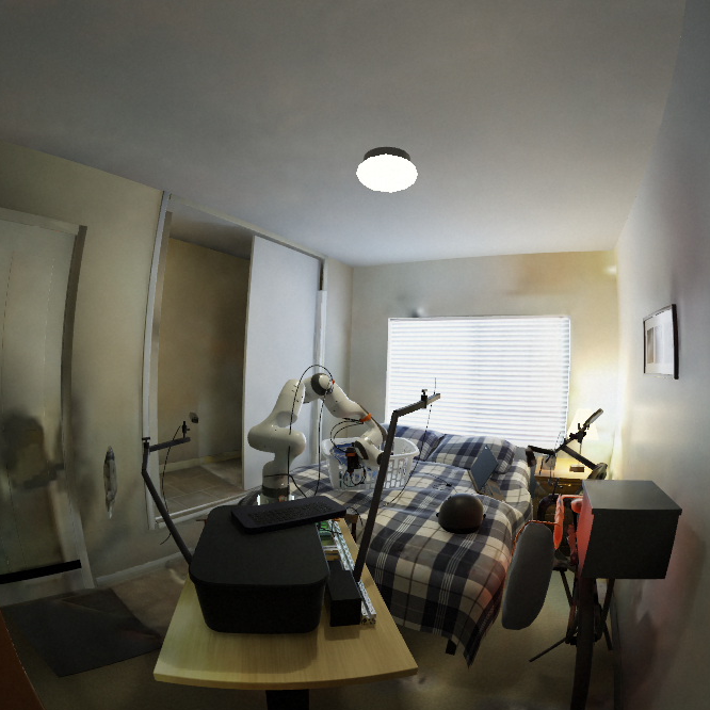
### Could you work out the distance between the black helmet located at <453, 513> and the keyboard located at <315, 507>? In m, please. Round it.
0.7 m

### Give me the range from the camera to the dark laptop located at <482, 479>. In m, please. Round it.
2.2 m

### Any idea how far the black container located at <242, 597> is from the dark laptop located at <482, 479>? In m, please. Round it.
1.8 m

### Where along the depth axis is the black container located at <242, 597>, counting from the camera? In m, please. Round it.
0.7 m

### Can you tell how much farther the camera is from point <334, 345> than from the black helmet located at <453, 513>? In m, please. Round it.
2.2 m

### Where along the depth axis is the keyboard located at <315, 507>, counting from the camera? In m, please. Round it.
1.2 m

